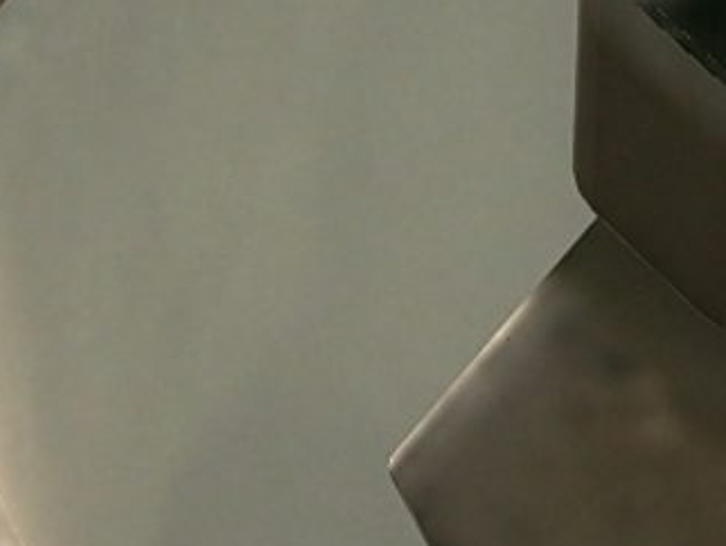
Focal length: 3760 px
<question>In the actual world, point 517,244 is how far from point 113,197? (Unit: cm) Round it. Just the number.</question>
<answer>8</answer>
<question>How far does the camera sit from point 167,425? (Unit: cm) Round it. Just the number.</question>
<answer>55</answer>
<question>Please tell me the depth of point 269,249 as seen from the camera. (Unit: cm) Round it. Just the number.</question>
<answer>55</answer>
